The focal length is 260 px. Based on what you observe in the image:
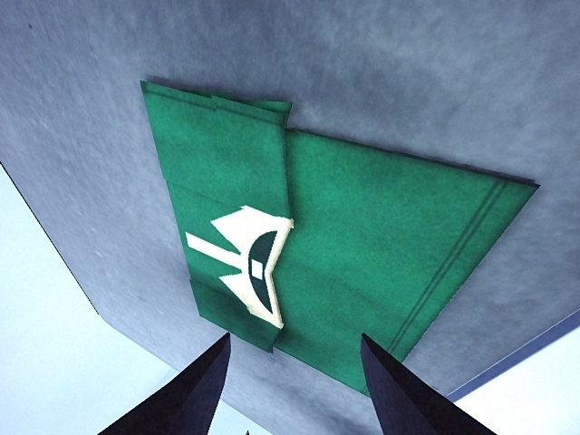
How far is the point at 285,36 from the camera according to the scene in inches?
6.03

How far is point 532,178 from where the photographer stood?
5.42 inches

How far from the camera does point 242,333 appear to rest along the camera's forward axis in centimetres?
37.2

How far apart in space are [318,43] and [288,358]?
390 mm

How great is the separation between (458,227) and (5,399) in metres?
1.03

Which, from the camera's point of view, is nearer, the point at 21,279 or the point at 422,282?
the point at 422,282

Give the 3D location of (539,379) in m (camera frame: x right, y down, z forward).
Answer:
(0.191, 0.124, 0.196)

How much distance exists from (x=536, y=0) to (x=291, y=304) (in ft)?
0.93

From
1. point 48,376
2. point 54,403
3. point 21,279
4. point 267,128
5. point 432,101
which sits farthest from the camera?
point 54,403

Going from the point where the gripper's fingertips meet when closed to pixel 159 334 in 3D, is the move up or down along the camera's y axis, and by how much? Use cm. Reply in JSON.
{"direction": "down", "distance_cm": 22.3}

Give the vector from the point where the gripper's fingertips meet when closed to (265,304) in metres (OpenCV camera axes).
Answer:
(-0.031, 0.045, 0.185)

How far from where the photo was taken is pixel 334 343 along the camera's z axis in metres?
0.30

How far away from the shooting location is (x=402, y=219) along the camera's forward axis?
17.8cm

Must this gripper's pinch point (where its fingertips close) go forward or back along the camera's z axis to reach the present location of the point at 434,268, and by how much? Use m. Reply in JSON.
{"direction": "forward", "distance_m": 0.065}

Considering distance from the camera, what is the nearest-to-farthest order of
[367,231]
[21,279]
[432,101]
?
1. [432,101]
2. [367,231]
3. [21,279]

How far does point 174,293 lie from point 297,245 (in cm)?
30.6

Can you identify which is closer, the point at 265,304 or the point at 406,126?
the point at 406,126

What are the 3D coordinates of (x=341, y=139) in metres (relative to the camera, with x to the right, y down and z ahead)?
(0.034, -0.052, 0.168)

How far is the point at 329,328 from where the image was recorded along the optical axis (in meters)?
0.29

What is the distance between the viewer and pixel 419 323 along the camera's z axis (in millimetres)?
223

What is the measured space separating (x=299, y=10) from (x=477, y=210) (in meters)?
0.15

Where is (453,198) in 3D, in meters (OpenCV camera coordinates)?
(0.100, -0.012, 0.156)

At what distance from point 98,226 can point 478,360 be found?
0.54 meters

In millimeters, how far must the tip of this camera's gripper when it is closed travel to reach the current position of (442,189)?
124

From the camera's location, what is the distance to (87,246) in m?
0.50

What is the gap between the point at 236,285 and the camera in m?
0.31

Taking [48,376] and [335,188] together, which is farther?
[48,376]
